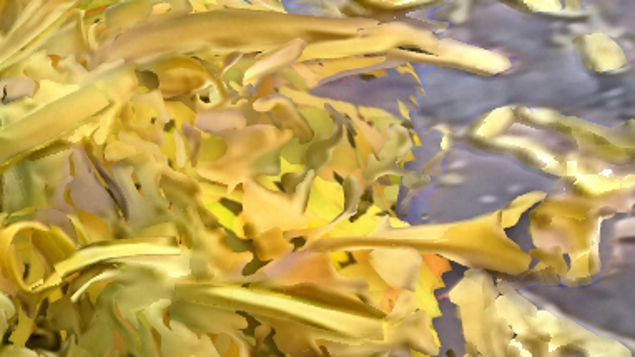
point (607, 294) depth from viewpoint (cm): 153
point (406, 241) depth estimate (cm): 145
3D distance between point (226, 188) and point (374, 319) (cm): 18
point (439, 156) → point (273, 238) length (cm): 27
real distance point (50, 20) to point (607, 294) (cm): 59
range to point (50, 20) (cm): 143
